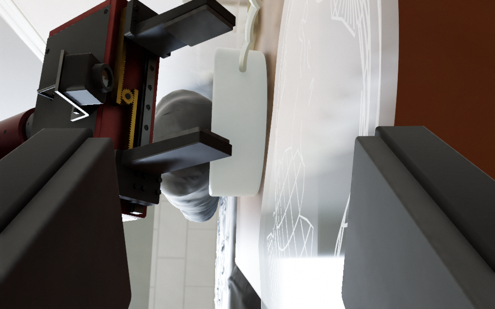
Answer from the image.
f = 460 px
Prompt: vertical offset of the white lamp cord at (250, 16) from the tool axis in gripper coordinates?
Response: Up by 1.3cm.

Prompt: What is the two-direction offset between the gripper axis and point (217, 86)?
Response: Left by 1.3cm and down by 3.0cm.

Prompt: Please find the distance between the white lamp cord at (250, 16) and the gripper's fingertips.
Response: 18.1cm.

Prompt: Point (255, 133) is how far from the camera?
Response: 27.3cm.

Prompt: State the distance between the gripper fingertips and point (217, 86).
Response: 21.4cm.

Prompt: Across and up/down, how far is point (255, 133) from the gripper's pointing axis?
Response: Right by 0.9cm and down by 5.7cm.

